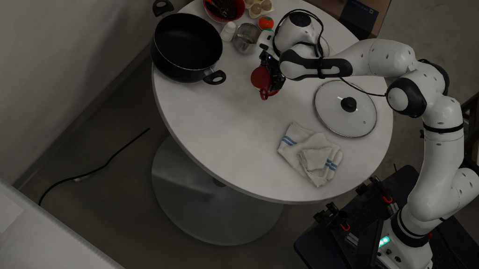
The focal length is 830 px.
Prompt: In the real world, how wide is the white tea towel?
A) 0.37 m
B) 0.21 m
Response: B

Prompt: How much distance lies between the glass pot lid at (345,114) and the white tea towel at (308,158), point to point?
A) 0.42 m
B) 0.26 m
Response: B

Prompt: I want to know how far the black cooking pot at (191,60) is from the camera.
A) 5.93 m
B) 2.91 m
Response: B

